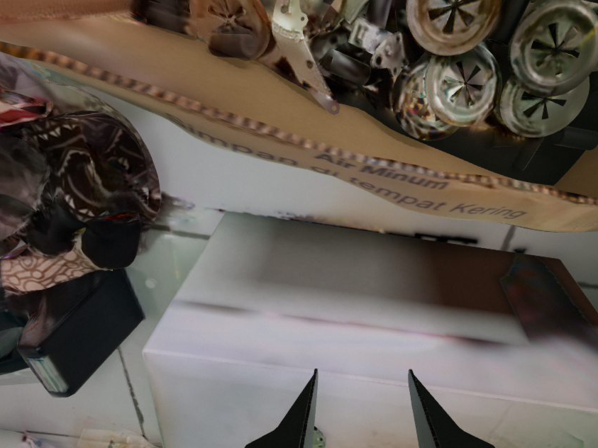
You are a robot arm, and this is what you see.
The gripper's remaining advance to be level with the spot at pixel (393, 181) is 0.9 in.
Relative to the jaws, the side-to-side position of the spot at pixel (23, 86) is 7.0 in left.
In its own frame, the gripper should go toward the spot at pixel (393, 181) by 0.4 in right and 2.1 in up.
In the tool frame, the up-or-down offset from the tool line to the spot at pixel (23, 86) is 3.5 in up.
The remaining forward travel before the fingers are even with the spot at pixel (23, 86) is 4.7 in.
